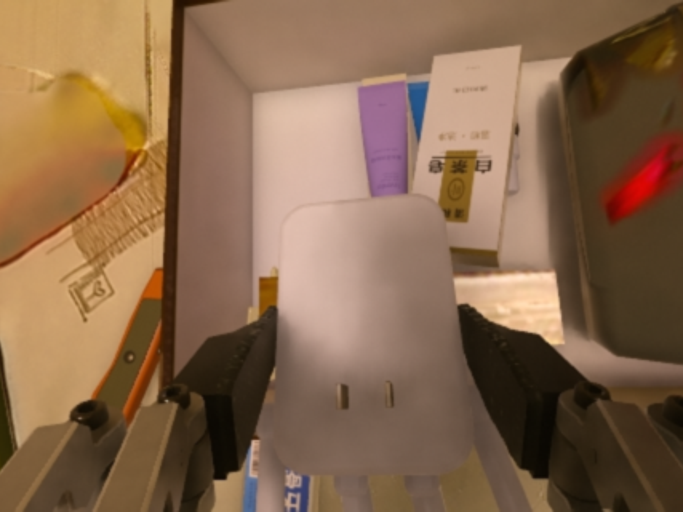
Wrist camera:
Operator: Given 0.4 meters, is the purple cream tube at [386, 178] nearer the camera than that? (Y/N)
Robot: Y.
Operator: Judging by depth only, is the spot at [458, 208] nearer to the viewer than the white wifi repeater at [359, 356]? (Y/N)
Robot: N.
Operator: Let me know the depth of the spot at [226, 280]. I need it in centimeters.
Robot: Around 26.7 centimeters.
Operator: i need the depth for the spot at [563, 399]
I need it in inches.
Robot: Around 2.8 inches.
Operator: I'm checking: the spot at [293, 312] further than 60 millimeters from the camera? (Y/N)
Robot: Y.
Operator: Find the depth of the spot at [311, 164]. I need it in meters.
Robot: Around 0.317 meters.
